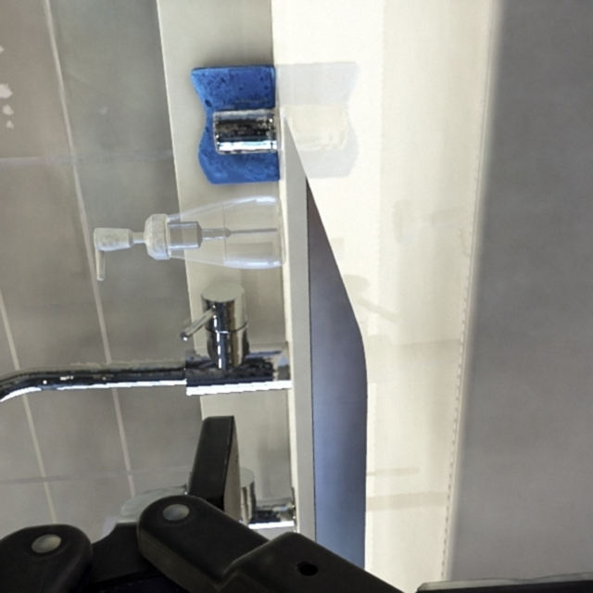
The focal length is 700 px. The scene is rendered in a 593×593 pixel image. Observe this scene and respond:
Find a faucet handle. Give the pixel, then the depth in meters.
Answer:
(230,318), 0.707 meters

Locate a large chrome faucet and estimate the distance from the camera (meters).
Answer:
(99, 377), 0.732 meters

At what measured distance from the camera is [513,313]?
119 mm

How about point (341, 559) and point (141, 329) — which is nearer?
point (341, 559)

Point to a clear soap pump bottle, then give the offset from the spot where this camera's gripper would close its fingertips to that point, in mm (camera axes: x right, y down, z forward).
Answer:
[245,243], offset (-76, -81, 494)

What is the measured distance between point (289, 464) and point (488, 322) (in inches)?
31.08

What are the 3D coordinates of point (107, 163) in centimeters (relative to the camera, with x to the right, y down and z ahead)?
(-19.2, -13.5, 71.1)

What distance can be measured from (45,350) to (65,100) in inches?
11.22

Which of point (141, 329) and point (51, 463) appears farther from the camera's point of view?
point (51, 463)

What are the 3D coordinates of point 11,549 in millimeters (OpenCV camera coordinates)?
(-41, 37, 101)

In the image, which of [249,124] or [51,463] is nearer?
[249,124]

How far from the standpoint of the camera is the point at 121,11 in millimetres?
651

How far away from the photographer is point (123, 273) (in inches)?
30.14

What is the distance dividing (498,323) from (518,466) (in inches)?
1.28

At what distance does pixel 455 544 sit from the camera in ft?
0.466

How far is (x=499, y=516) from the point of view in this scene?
0.140 metres

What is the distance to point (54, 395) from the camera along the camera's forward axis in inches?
32.49

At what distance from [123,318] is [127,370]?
7.3 centimetres

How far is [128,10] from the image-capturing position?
65.1cm

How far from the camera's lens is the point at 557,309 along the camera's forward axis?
0.120 meters
